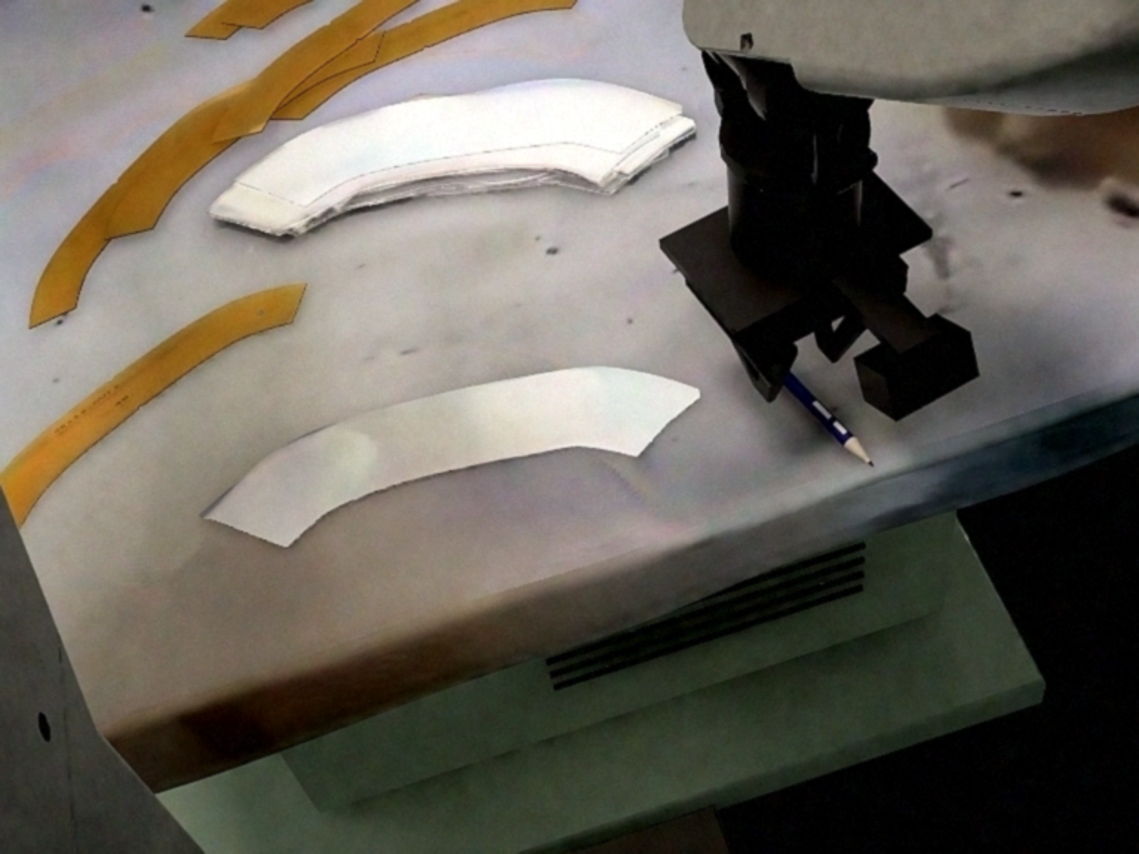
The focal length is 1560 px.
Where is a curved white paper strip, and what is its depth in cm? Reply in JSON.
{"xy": [528, 415], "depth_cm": 80.4}
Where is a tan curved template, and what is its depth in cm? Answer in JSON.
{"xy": [74, 441], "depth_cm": 83.3}
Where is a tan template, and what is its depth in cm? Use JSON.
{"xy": [157, 178], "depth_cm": 94.1}
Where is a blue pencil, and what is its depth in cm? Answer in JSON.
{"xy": [792, 383], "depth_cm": 78.7}
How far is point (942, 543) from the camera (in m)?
1.43
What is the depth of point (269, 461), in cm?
80.8
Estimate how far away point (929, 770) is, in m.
1.50
